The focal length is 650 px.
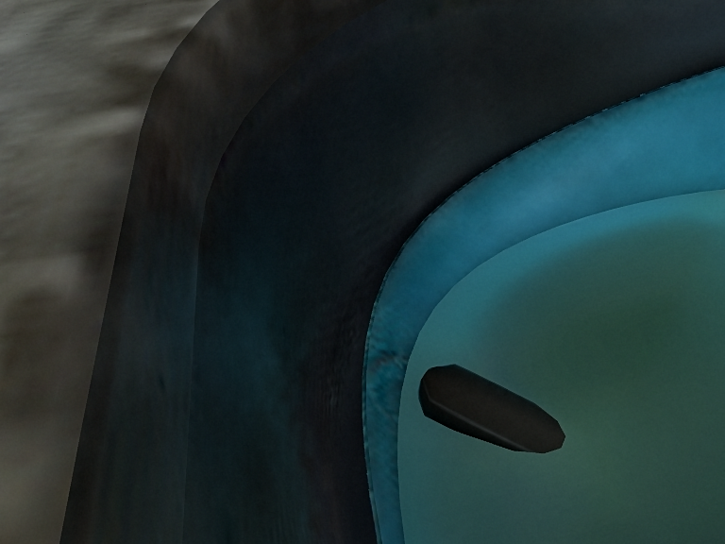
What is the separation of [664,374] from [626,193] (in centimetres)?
7.0

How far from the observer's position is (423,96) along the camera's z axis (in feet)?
0.600

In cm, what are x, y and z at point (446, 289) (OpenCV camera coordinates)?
(2.5, 0.5, 19.4)

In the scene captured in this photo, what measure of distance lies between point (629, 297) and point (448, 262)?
0.169ft

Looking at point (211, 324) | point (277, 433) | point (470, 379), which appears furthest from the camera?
point (470, 379)

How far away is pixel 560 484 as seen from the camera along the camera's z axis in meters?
0.143

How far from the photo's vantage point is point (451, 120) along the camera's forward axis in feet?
0.631

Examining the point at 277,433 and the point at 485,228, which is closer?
the point at 277,433

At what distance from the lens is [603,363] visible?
0.536 ft

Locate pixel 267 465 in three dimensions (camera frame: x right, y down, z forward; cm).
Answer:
(-1.6, 3.2, 10.9)

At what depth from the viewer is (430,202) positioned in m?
0.205

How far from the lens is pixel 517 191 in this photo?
0.669ft

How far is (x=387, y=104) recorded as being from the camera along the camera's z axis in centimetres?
17.6

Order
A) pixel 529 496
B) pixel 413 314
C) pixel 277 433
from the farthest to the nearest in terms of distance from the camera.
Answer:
pixel 413 314 → pixel 529 496 → pixel 277 433

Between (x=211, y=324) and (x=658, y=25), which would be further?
(x=658, y=25)

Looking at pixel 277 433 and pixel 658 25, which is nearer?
pixel 277 433

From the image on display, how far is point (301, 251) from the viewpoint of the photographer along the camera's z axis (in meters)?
0.160

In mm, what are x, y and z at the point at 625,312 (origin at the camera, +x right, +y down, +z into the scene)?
(70, 11, 174)

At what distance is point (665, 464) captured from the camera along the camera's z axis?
141mm

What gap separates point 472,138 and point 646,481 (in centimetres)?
10.9

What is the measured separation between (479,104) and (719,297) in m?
0.085

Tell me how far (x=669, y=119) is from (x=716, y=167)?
21 mm

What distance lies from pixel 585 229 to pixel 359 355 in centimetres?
8.0
